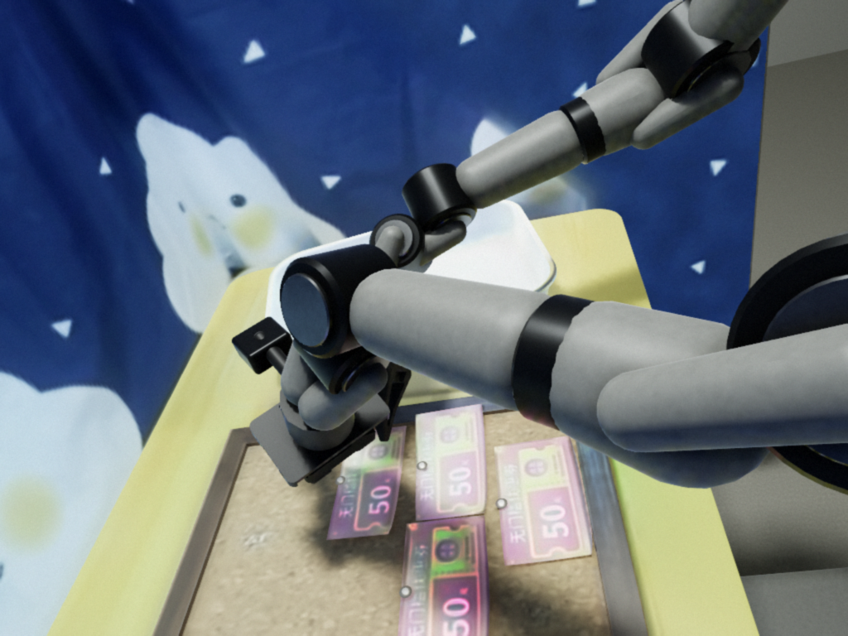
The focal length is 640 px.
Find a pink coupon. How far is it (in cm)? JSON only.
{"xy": [454, 477], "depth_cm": 60.2}
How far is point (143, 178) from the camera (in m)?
0.886
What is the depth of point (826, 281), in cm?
20.1
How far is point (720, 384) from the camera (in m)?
0.210
